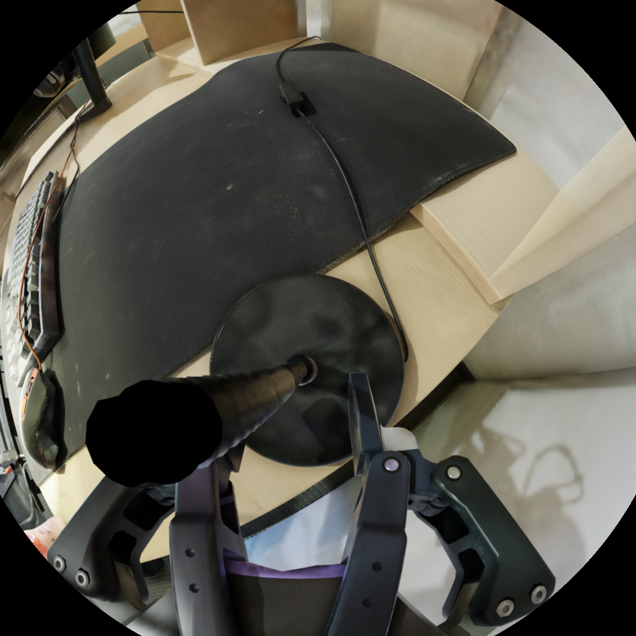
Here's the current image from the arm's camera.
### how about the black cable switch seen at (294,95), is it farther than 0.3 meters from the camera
No.

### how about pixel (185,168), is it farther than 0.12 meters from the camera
Yes.

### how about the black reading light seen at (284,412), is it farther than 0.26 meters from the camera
No.

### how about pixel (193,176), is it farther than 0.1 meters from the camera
Yes.

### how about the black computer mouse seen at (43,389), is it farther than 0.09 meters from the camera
Yes.

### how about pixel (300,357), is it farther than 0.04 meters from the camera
Yes.

